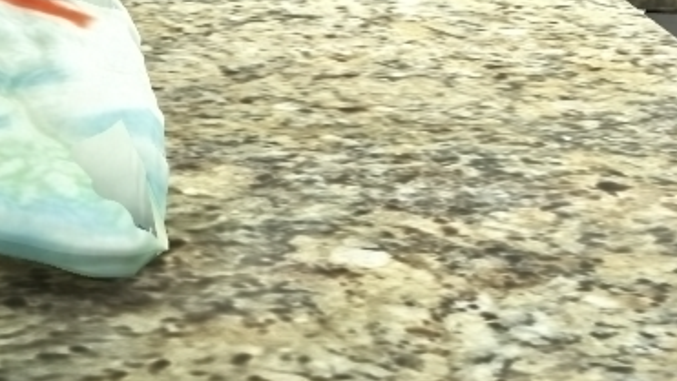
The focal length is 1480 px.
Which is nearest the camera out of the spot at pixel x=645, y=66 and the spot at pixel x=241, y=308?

spot at pixel x=241, y=308

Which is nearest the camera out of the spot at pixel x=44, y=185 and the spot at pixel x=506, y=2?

spot at pixel x=44, y=185

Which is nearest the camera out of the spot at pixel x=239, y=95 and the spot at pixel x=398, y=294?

spot at pixel x=398, y=294

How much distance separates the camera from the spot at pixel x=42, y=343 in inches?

14

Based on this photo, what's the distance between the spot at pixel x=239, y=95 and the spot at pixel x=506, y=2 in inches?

8

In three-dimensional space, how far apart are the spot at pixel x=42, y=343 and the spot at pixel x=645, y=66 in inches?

13

